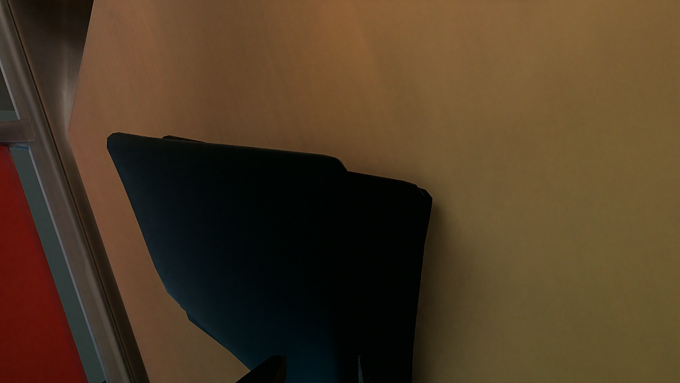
The camera sees the folded towel seen at (250, 275) at a depth of 10.9 centimetres.
The camera sees point (475, 221) at a depth of 9.1 centimetres.
The camera sees point (495, 156) at a depth of 8.3 centimetres.
The camera sees point (349, 258) at a depth of 8.6 centimetres.
The camera sees point (37, 40) at a depth of 53.1 centimetres.
The camera sees point (3, 183) at a depth of 47.7 centimetres.
From the camera's viewpoint, the farther of point (258, 115) and point (562, 326) is point (258, 115).
Between the folded towel seen at (250, 275) and point (37, 40), the distance is 84.4 centimetres.
